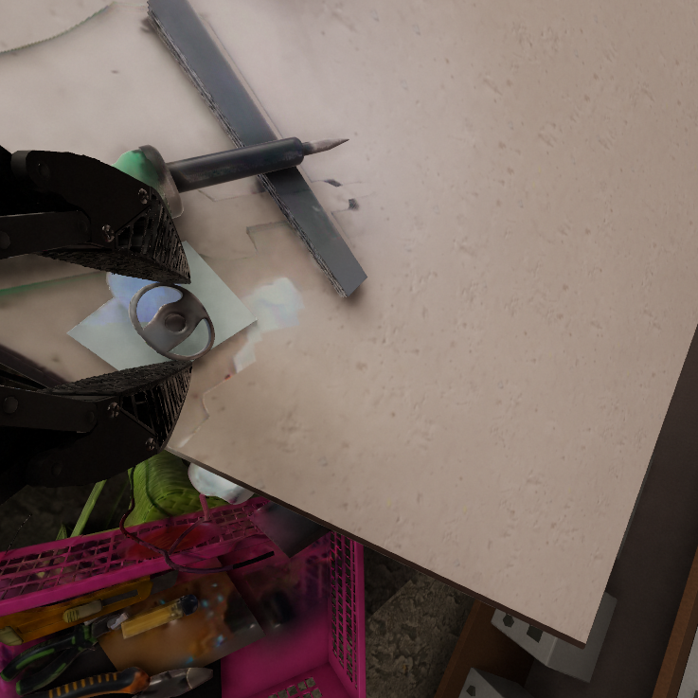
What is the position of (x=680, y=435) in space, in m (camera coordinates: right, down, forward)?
(1.121, 0.290, 1.389)

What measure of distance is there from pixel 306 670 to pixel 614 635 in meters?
1.123

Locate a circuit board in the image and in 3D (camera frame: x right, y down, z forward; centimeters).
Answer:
[175,646], at (-21.0, 35.9, 50.1)

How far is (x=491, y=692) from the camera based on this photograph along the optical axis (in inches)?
43.87

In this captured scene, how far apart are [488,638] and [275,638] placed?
0.937 meters

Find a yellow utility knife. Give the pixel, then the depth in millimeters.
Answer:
(77, 613), 444 millimeters

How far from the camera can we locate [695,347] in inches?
59.45

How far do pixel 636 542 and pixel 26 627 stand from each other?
157.0 centimetres

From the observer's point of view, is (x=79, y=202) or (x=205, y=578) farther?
(x=205, y=578)

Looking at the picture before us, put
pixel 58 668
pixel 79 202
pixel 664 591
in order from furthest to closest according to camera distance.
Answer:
pixel 664 591, pixel 58 668, pixel 79 202

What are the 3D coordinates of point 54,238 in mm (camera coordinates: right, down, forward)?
(-71, -27, 99)

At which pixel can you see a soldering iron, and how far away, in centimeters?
[147,155], 17.8 centimeters

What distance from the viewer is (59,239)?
10.1 centimetres

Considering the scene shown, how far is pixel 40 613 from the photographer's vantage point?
0.433 meters

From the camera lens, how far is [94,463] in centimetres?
11.4

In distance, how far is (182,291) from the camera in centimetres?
18.9

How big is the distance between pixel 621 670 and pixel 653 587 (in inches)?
9.72

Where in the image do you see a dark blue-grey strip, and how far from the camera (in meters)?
[210,79], 0.207 meters

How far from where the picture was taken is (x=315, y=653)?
0.614m

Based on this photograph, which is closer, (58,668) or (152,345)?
(152,345)

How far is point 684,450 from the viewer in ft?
4.453
